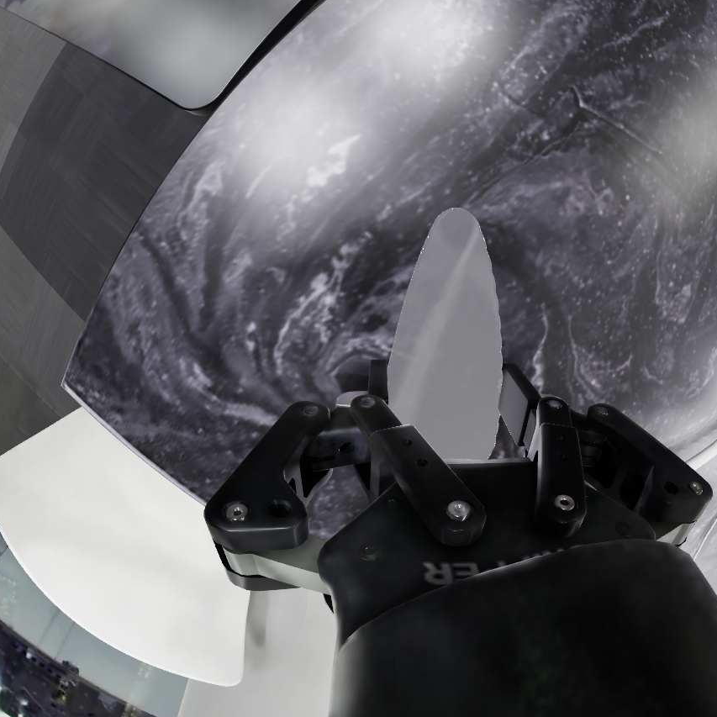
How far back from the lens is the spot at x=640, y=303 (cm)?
Depth: 15.0 cm.

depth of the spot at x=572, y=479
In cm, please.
It's 7.9 cm away.

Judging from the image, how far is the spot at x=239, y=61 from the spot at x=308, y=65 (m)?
Approximately 0.118 m.

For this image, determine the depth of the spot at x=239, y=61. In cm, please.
Somewhere near 18.6 cm.

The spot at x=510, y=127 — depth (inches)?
The camera is 4.9 in from the spot at x=510, y=127.

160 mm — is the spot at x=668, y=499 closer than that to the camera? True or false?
true

